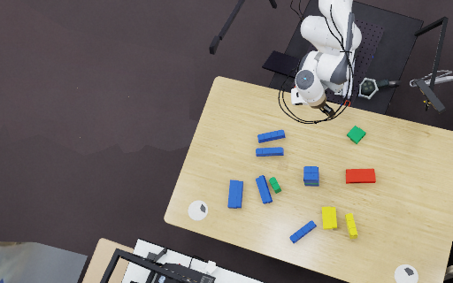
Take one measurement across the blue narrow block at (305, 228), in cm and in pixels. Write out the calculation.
Real size ≈ 12.7 cm
Opposite edges: (291, 240), (314, 222)
Apparent size = √((314 - 291)² + (240 - 222)²) = 29 px
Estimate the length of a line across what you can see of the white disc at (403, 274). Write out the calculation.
Real size ≈ 9.0 cm
Opposite edges: (394, 274), (417, 274)
Apparent size = 417 - 394 = 23 px
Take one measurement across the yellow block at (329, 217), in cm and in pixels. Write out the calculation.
Real size ≈ 9.4 cm
Opposite edges: (328, 207), (330, 228)
Apparent size = √((330 - 328)² + (228 - 207)²) = 21 px
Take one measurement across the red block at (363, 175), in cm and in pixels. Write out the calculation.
Real size ≈ 12.3 cm
Opposite edges: (345, 176), (374, 175)
Apparent size = √((374 - 345)² + (176 - 175)²) = 29 px
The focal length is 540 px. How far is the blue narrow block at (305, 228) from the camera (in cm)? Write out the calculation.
Distance = focal length × real size / apparent size = 540 × 12.7 / 29 = 236.5 cm
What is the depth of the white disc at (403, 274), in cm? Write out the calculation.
Distance = focal length × real size / apparent size = 540 × 9.0 / 23 = 211.3 cm
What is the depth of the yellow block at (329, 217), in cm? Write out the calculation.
Distance = focal length × real size / apparent size = 540 × 9.4 / 21 = 241.7 cm
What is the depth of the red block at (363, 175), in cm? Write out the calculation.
Distance = focal length × real size / apparent size = 540 × 12.3 / 29 = 229.0 cm
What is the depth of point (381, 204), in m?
2.33
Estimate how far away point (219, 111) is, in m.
2.61
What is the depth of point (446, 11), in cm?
338.0
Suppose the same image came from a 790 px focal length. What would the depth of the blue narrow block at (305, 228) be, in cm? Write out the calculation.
Distance = focal length × real size / apparent size = 790 × 12.7 / 29 = 346.0 cm
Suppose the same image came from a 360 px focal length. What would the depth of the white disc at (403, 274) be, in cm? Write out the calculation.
Distance = focal length × real size / apparent size = 360 × 9.0 / 23 = 140.9 cm
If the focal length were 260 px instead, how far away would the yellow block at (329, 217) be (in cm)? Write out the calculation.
Distance = focal length × real size / apparent size = 260 × 9.4 / 21 = 116.4 cm
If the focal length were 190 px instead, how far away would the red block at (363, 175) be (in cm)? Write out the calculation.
Distance = focal length × real size / apparent size = 190 × 12.3 / 29 = 80.6 cm
